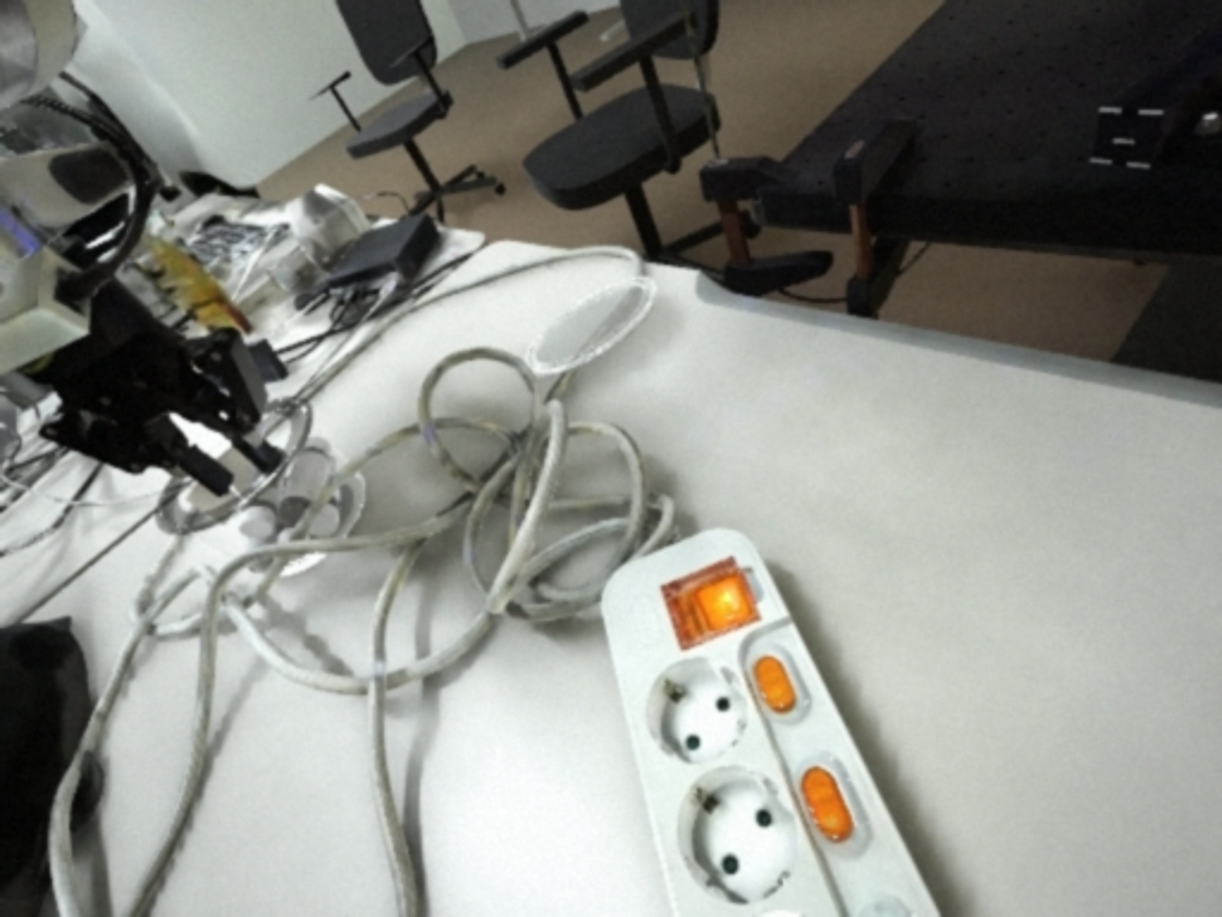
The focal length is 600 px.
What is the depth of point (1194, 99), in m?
0.31
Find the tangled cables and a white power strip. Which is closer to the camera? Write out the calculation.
Tangled cables: pixel (516, 462), depth ≈ 37.1 cm
White power strip: pixel (702, 617), depth ≈ 25.1 cm
Comparison: 25.1 < 37.1
Closer: white power strip
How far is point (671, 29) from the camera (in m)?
1.17
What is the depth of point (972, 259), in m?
1.45
